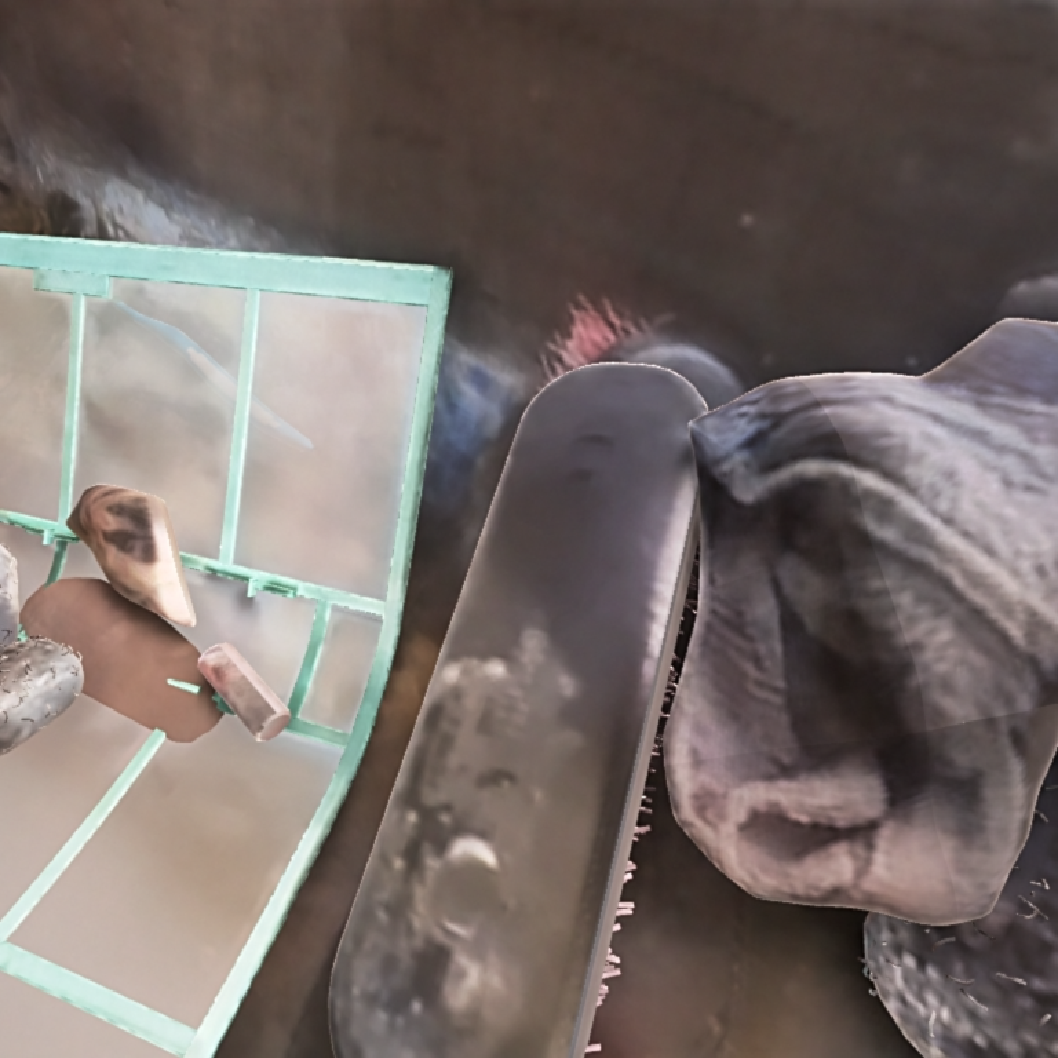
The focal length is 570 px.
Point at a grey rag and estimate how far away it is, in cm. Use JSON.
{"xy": [923, 751], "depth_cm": 10.6}
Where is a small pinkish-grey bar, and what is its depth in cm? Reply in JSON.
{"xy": [267, 714], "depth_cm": 19.1}
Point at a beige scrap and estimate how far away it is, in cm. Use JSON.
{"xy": [123, 536], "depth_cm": 21.4}
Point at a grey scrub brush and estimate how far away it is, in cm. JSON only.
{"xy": [573, 674], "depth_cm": 13.1}
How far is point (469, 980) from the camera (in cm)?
11.4
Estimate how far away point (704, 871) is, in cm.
15.5
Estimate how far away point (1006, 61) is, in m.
0.12
